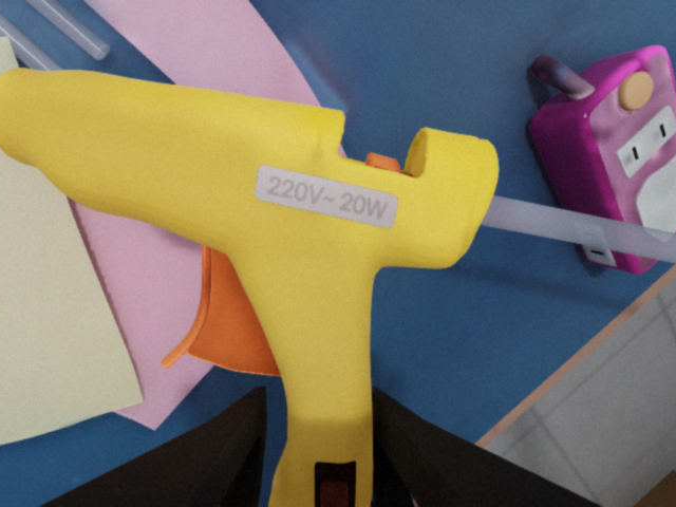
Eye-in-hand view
The Euclidean distance from the clear glue stick at [53, 6] to the yellow hot glue gun at [258, 186] measures 113mm.
The z-distance from the camera to the yellow hot glue gun at [258, 186] is 76mm.
From the viewpoint of this photo, the clear glue stick at [53, 6] is 122mm away.
From the viewpoint of this photo, the purple power strip at [631, 150] is 182mm away.
As for pixel [117, 155] and pixel [588, 411], the farther away is pixel [588, 411].
